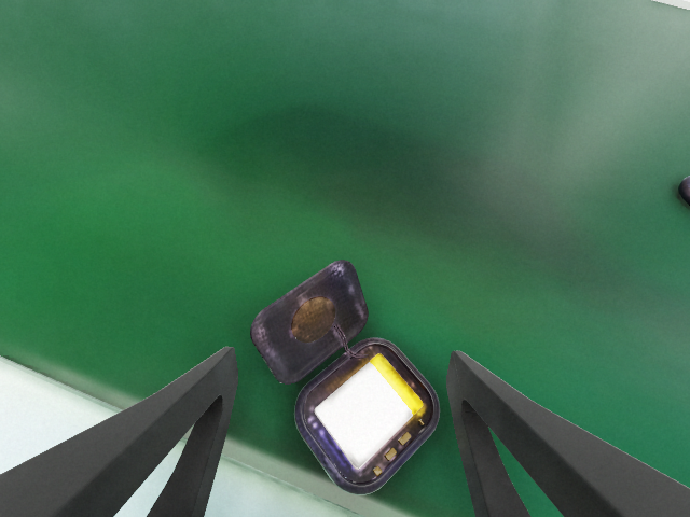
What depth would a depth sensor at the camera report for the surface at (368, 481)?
~11.6 centimetres
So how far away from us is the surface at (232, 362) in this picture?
~10.8 centimetres
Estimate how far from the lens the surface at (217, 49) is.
~24.6 centimetres
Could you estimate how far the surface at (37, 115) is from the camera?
~19.9 centimetres
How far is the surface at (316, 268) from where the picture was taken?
~16.5 centimetres
